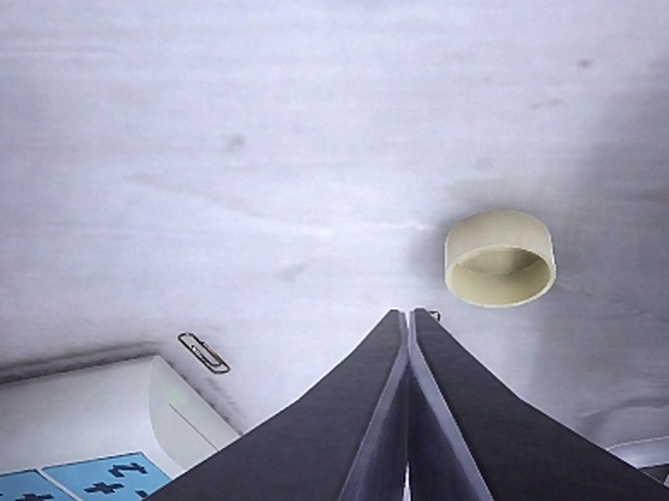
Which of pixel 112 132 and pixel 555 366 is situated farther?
pixel 555 366

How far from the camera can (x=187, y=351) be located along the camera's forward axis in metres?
0.35

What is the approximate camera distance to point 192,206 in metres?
0.29

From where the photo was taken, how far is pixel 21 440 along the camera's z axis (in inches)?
13.91

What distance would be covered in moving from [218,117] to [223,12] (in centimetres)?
3.4

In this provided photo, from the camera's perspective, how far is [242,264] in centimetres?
31.3

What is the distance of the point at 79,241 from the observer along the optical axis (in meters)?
0.31

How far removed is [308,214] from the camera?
0.29 meters

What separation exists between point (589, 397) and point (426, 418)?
0.25 metres

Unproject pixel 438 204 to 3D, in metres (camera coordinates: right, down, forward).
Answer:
(0.028, -0.013, 0.288)

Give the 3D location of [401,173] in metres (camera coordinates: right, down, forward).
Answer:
(0.017, -0.020, 0.278)

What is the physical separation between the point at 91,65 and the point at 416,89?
0.08 m

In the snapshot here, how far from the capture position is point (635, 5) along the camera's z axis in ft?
0.76

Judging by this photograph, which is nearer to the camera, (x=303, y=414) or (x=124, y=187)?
(x=303, y=414)

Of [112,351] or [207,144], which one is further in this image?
[112,351]

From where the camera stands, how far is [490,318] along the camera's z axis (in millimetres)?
332

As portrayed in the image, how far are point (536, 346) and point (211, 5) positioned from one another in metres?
0.17
